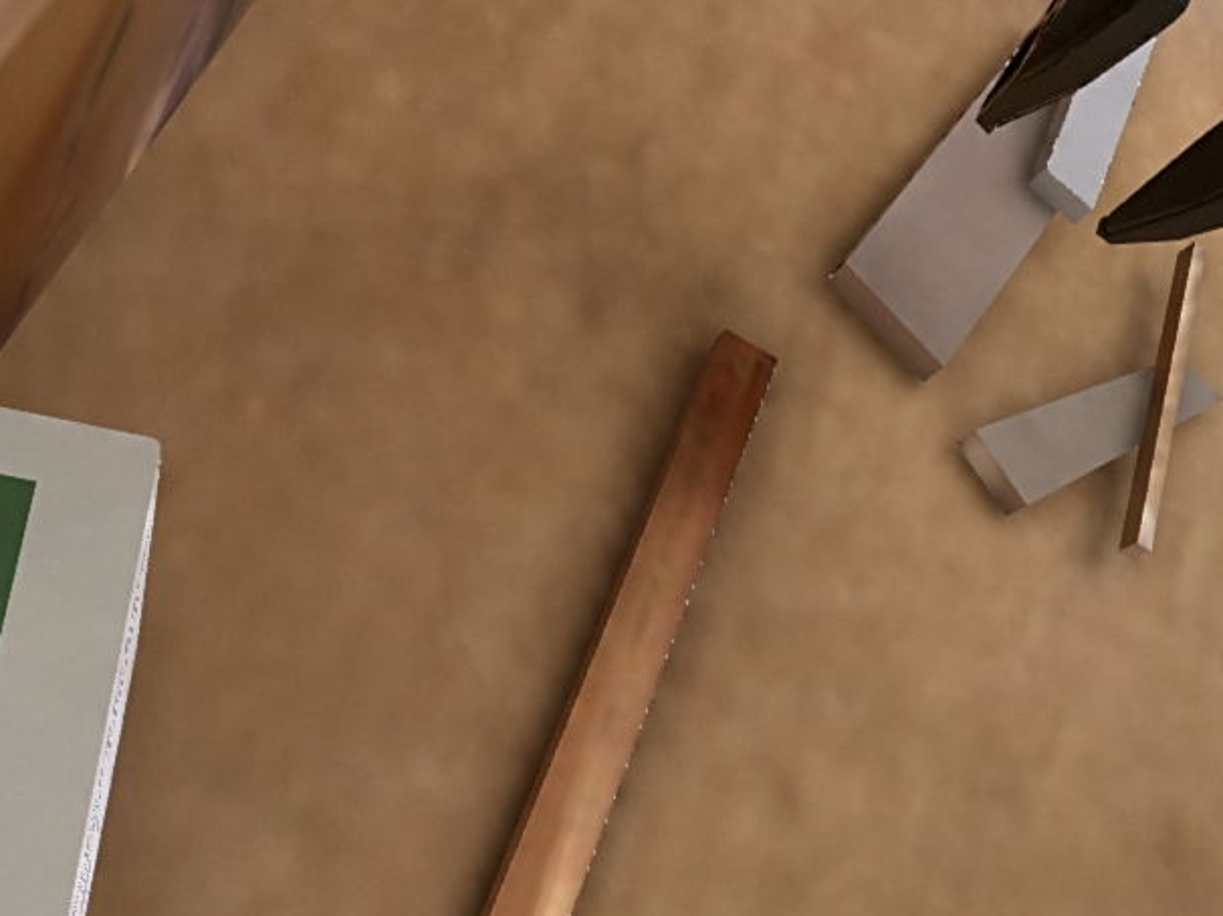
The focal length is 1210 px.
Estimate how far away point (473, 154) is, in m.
0.31
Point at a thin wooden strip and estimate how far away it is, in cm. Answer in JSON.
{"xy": [632, 644], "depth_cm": 26.6}
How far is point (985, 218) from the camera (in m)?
0.35
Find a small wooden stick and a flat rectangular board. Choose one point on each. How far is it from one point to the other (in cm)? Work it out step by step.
Small wooden stick: at (1149, 479), depth ≈ 32.7 cm
Flat rectangular board: at (913, 277), depth ≈ 32.9 cm
Difference in the image plane ≈ 8.4 cm
Depth difference = 32.9 - 32.7 = 0.2 cm
Straight-line distance = √(difference in the image plane² + depth difference²) = √(8.4² + 0.2²) = 8.4 cm
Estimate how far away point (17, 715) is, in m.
0.12
